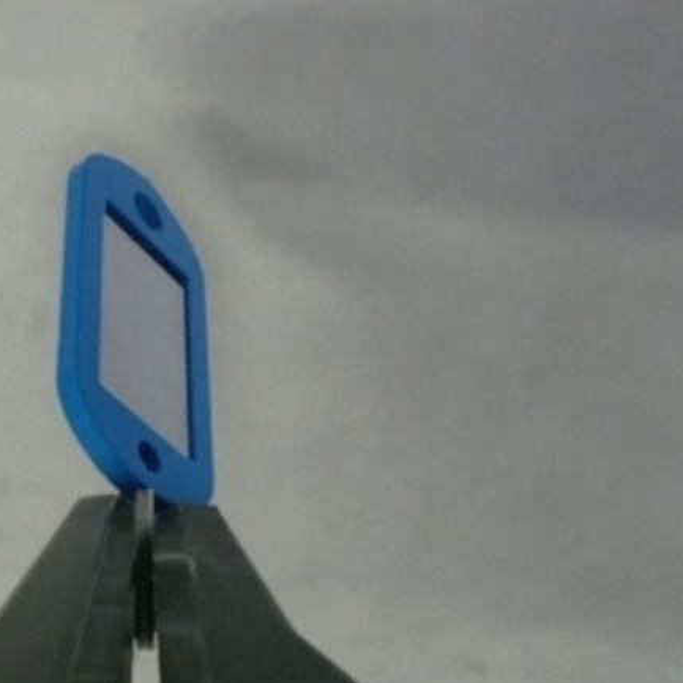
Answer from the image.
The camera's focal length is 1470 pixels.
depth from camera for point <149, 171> 19 cm
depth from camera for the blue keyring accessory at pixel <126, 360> 15 cm
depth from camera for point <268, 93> 19 cm
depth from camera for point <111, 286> 16 cm
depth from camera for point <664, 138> 19 cm
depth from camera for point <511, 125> 19 cm
